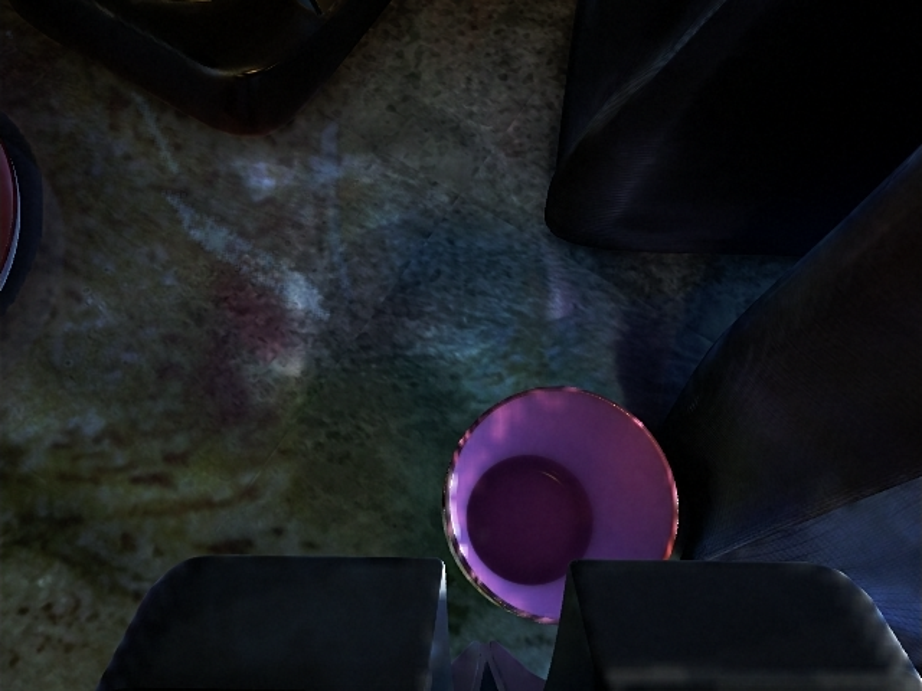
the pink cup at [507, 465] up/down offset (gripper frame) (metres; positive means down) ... 0.065
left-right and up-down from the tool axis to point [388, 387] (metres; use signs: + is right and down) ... [-0.044, 0.051]
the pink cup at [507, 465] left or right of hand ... right
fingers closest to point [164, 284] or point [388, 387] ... point [388, 387]
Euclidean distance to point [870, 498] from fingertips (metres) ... 0.246
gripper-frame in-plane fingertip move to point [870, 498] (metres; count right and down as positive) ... [0.174, 0.081]
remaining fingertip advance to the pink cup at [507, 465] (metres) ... 0.154
